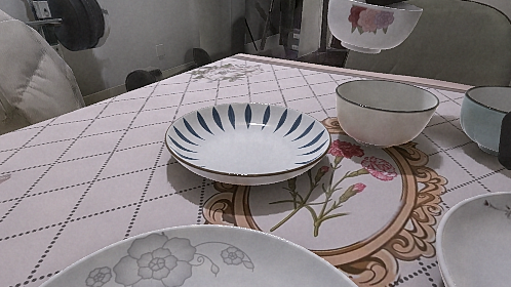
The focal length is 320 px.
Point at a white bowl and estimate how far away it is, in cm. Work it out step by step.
Position in the image: (355, 19)
Endpoints: (327, 16), (410, 32)
Size in pixels = √((410 − 327)² + (32 − 16)²) = 85 px
Real size ≈ 10.3 cm
Depth = focal length × real size ÷ size in pixels = 320 × 10.3 ÷ 85 = 38.8 cm
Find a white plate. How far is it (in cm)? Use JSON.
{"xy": [249, 127], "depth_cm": 42.0}
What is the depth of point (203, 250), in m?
0.219
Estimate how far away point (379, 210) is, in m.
0.291
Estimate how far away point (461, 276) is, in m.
0.213
